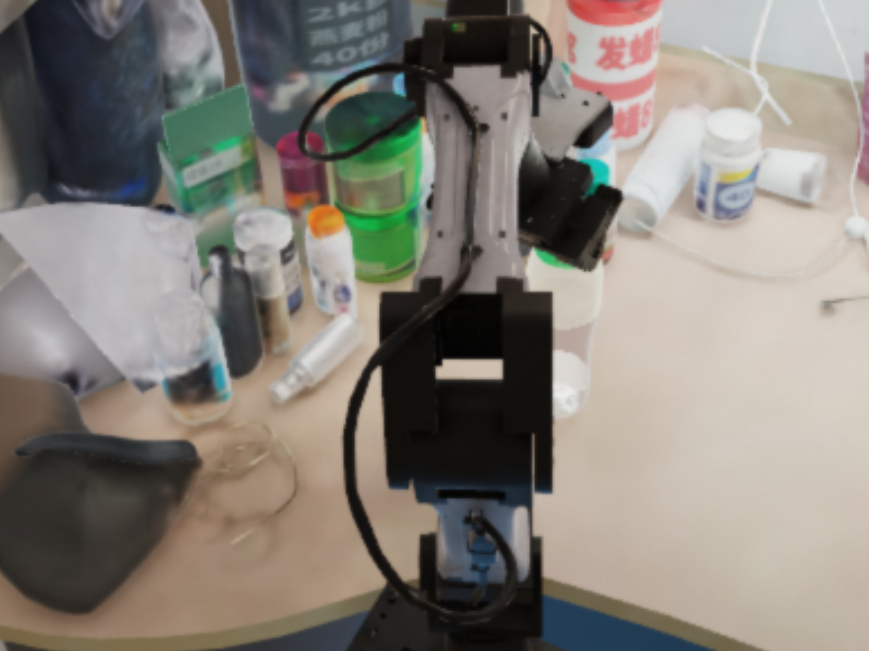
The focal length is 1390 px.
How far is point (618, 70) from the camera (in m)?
1.45
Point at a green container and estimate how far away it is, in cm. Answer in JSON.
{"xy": [382, 189], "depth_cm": 133.3}
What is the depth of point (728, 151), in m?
1.36
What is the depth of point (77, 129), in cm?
137.3
